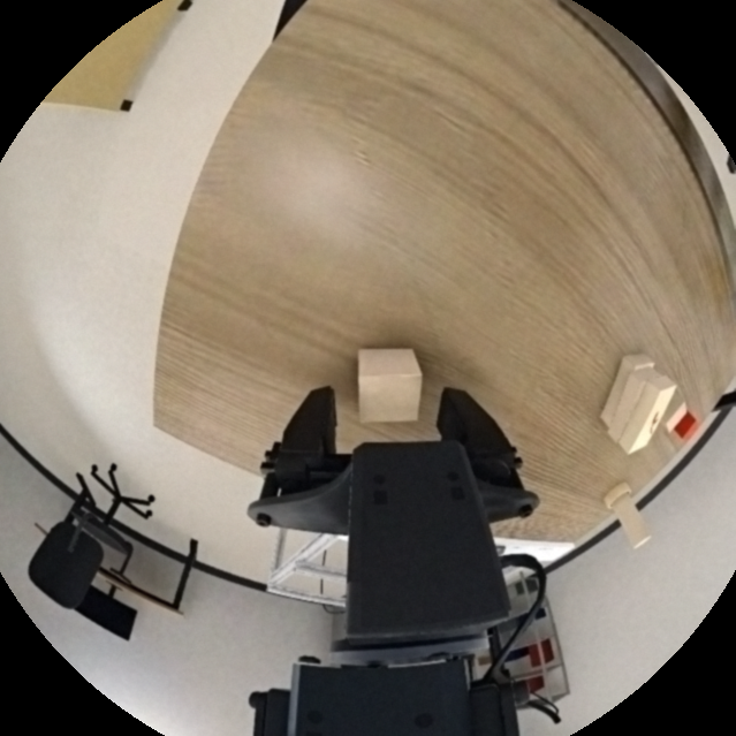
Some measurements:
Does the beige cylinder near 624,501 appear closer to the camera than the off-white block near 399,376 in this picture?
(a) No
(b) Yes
a

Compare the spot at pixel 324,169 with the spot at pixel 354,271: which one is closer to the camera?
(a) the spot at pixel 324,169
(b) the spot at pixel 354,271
a

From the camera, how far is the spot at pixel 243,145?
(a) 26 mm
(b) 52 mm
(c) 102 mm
c

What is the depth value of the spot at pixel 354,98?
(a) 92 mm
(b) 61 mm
a

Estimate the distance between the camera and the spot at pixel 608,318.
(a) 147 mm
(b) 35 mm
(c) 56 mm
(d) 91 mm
a

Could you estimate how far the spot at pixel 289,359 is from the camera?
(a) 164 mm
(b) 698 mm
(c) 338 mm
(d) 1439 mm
a

